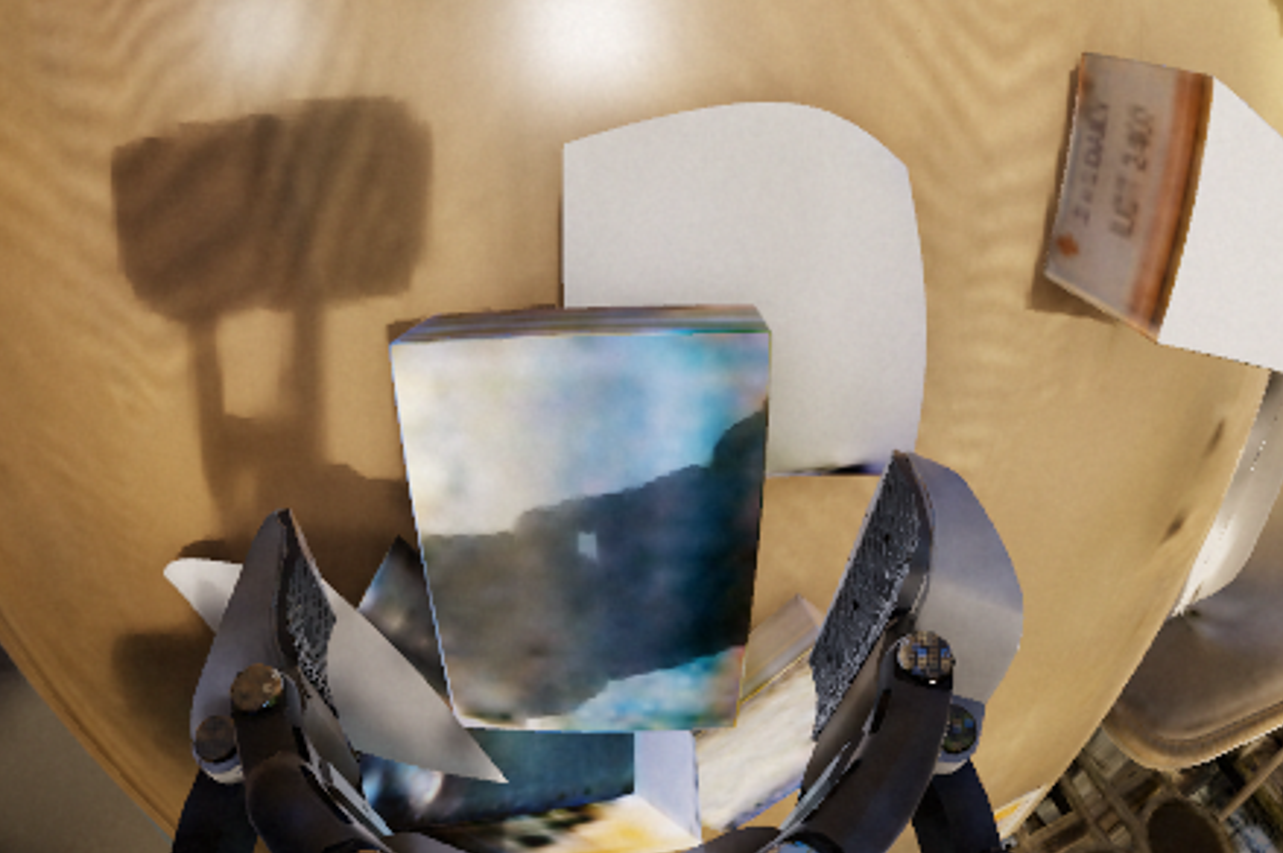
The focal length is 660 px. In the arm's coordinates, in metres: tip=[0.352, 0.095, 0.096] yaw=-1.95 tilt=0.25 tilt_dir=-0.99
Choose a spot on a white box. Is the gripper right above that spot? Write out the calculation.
White box: at (1164, 235)
Where the gripper would land: (578, 473)
Gap right in the image ≈ 0.157 m
Gap up in the image ≈ 0.055 m
Image right, in the arm's axes = (cos(yaw), sin(yaw)) = (cos(-1.95), sin(-1.95)) = (-0.370, -0.929)
Image up, in the arm's axes = (-sin(yaw), cos(yaw)) = (0.929, -0.370)
Move = gap right × image right + gap up × image up = 0.157 × (-0.370, -0.929) + 0.055 × (0.929, -0.370) = (-0.007, -0.166) m
Target = tip + move = (0.352, 0.095) + (-0.007, -0.166) = (0.345, -0.071) m
Distance to move = √((-0.007)² + (-0.166)²) = 0.166 m
Lined up (within 0.02 m)? 0.166 ≥ 0.02, so no
